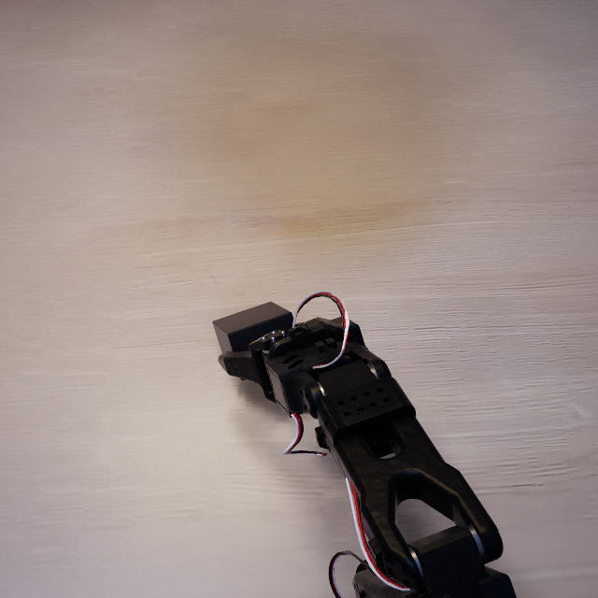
Give me the range from the camera to point [179, 3]. Answer: approx. 1063 millimeters
Can you tell how far point [96, 591] is from the camera? Answer: approx. 816 millimeters
depth of point [249, 179] Answer: approx. 978 millimeters
